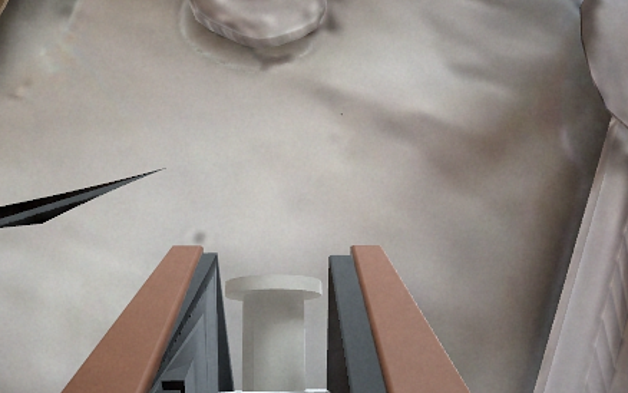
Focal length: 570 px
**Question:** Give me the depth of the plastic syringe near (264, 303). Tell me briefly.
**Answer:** 0.081 m or so.

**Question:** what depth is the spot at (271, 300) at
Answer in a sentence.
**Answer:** The camera is 0.081 m from the spot at (271, 300).

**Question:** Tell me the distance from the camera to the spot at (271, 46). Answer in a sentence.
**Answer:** The depth is 0.138 m.

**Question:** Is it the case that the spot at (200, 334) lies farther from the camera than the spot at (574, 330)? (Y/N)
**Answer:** N.

